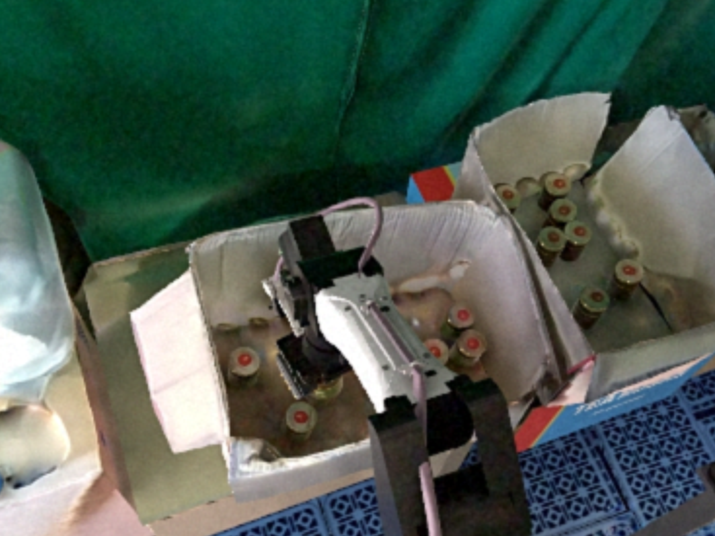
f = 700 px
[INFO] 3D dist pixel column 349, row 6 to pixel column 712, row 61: 0.90 m
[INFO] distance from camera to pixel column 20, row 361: 0.93 m
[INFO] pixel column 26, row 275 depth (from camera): 0.90 m
